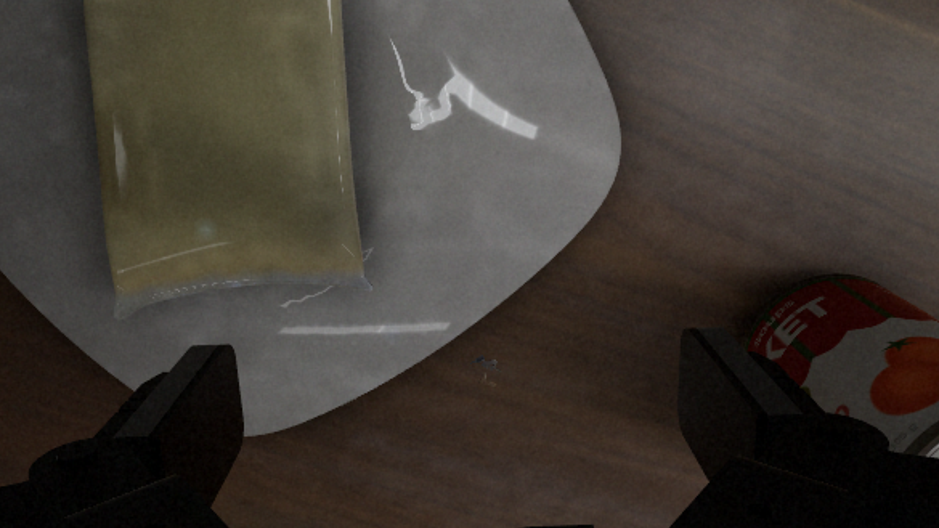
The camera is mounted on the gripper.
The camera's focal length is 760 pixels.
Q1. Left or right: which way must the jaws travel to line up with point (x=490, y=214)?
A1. Right.

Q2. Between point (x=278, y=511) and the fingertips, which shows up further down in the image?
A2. Point (x=278, y=511).

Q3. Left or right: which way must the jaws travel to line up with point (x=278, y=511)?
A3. Left.

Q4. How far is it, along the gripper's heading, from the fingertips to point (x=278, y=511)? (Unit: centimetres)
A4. About 12.6 centimeters.

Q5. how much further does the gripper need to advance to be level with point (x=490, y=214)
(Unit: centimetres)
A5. About 10.7 centimeters.

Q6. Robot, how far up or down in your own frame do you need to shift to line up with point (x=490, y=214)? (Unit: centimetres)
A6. Up: 0.7 centimeters.

